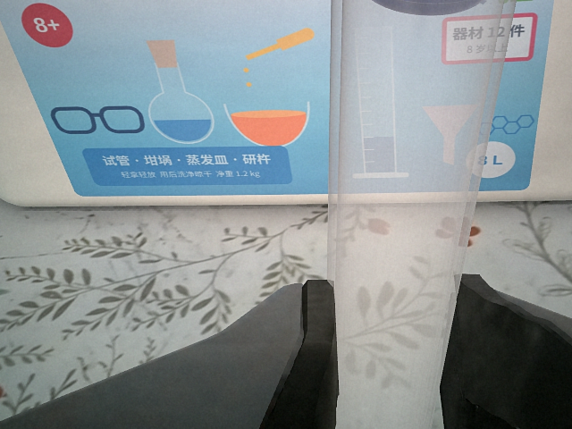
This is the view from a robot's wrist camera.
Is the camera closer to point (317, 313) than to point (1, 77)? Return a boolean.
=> True
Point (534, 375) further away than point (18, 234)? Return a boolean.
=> False
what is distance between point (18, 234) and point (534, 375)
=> 12.4 in
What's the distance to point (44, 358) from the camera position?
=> 11.7 in
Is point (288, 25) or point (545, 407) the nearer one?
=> Point (545, 407)
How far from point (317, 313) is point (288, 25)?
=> 8.1 in
